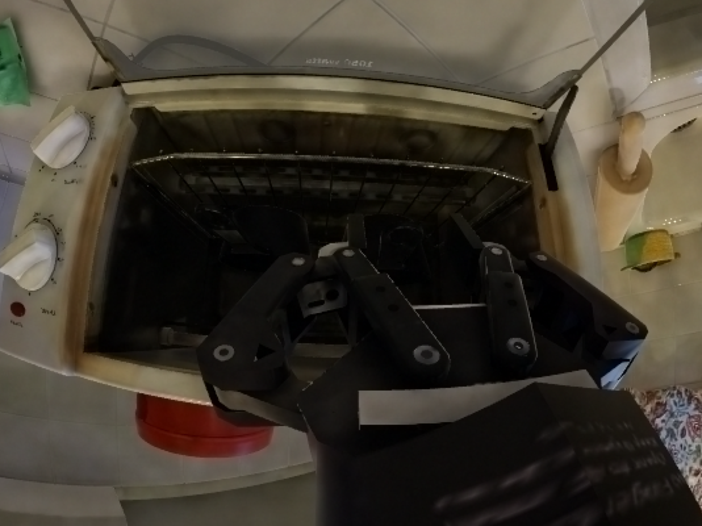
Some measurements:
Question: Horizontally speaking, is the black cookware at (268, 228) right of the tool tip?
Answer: No.

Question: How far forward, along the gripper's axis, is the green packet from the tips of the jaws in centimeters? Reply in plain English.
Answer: The green packet: 2.1 cm.

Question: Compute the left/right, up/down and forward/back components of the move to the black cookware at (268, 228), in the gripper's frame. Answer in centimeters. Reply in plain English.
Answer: Go 8.7 cm to the left, 3.5 cm down and 7.1 cm forward.

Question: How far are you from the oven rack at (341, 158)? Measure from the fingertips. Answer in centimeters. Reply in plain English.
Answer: It measures 5.2 cm.

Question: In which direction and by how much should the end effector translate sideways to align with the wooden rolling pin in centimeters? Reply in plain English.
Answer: My estimate is 23.2 cm to the right.

